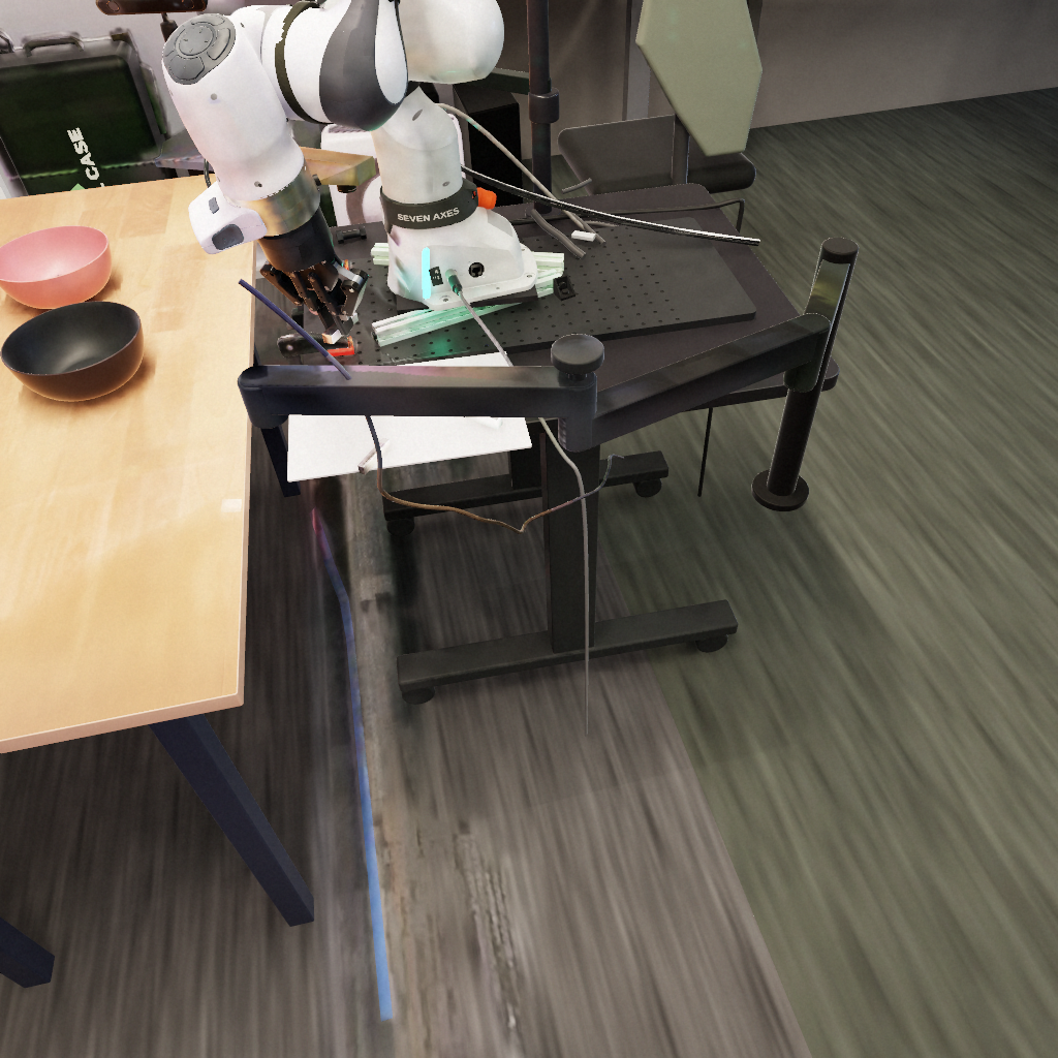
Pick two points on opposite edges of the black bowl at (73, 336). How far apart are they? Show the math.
Real size: about 17.0 cm
Edges: (8, 369), (143, 335)
Size in the image = sqrt((143 - 8)^2 + (369 - 335)^2) = 139 px
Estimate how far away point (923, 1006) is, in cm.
121.1
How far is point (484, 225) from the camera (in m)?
1.167
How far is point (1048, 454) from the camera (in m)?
2.020
